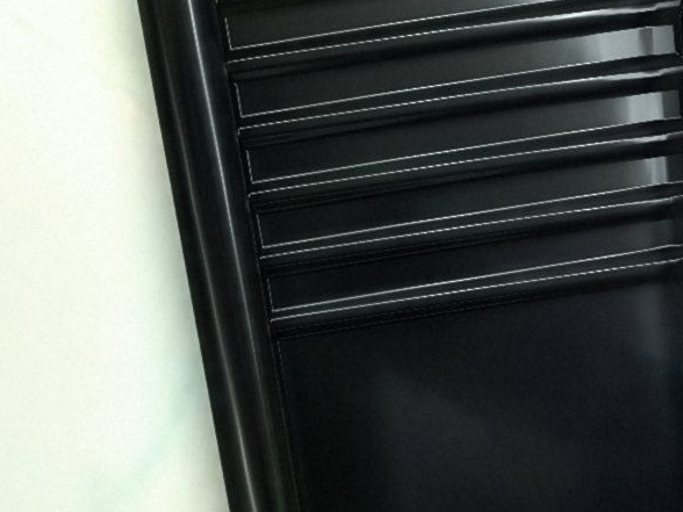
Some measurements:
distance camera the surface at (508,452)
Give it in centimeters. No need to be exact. 24
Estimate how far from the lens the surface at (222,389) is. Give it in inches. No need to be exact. 8
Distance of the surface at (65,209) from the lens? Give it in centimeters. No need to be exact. 23
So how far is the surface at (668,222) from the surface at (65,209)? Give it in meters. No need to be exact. 0.16
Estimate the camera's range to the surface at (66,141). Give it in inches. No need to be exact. 9
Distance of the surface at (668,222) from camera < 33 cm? yes
